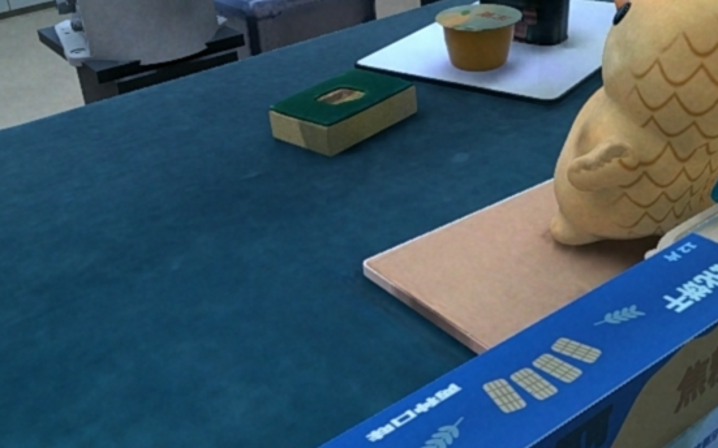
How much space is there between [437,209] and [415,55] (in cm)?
32.1

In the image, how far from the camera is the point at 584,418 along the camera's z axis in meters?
0.312

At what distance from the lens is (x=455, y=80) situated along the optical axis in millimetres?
850

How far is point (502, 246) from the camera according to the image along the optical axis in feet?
1.876

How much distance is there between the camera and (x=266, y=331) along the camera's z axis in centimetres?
52.7

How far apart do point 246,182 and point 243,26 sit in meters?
0.486

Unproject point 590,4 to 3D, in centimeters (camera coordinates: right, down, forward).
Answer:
(26.5, -25.1, 102.9)

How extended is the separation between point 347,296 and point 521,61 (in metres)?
0.420

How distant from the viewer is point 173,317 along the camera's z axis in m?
0.547

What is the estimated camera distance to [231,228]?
2.098ft

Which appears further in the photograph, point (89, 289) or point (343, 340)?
point (89, 289)

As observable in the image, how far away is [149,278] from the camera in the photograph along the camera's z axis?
1.932ft

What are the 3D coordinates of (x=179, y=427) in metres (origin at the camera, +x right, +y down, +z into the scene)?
(-0.092, 0.105, 0.459)

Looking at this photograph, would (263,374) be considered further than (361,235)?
No

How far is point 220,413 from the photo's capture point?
18.34 inches

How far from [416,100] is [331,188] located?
0.154 metres

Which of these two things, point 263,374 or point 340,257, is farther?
point 340,257
